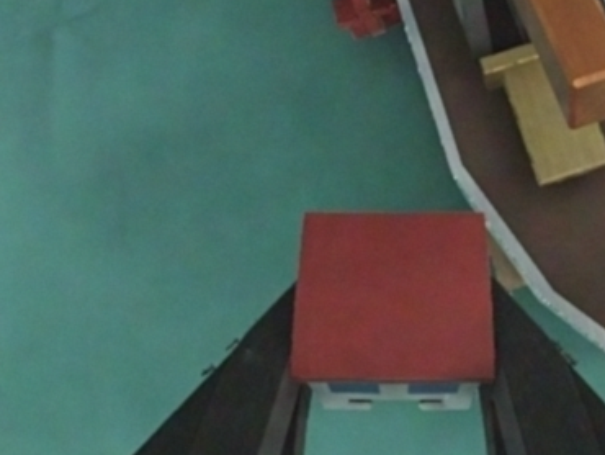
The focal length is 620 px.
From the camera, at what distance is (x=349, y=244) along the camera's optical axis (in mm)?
108

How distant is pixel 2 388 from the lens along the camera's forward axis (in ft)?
0.846

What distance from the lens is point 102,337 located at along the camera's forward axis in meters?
0.240

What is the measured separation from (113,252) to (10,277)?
6.2 centimetres

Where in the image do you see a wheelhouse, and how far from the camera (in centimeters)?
(421,306), 10.1 centimeters

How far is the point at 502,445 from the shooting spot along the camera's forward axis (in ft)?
0.323

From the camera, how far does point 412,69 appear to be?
8.23 inches

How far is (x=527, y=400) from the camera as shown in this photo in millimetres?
83

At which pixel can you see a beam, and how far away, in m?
(556,0), 0.067 m

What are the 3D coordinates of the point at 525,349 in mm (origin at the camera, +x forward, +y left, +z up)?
(94, -36, -20)

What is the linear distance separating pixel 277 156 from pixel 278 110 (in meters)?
0.017

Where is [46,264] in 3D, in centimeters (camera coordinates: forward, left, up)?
(25.6, 11.2, -1.7)

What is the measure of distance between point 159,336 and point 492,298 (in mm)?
153

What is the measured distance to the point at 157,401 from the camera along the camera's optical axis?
0.746 feet

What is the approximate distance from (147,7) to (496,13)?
0.543 ft

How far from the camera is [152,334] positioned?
232 mm

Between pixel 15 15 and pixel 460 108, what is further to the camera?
pixel 15 15
